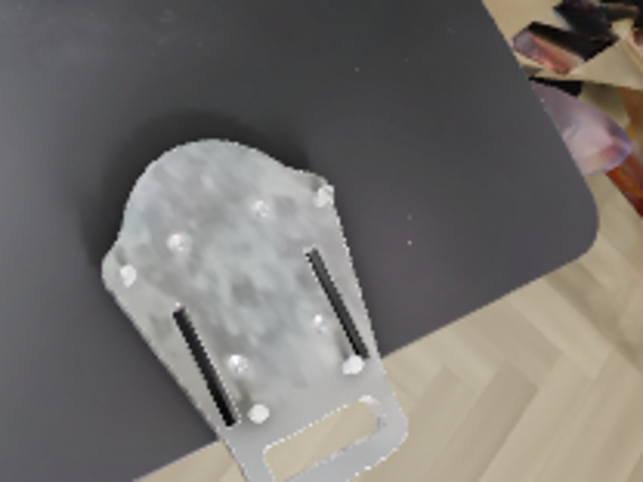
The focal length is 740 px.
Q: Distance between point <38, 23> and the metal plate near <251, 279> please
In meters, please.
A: 0.292
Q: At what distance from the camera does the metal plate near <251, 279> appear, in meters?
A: 0.545
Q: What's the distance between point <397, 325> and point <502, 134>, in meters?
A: 0.219
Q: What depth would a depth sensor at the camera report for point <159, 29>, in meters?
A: 0.613
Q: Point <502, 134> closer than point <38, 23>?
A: no
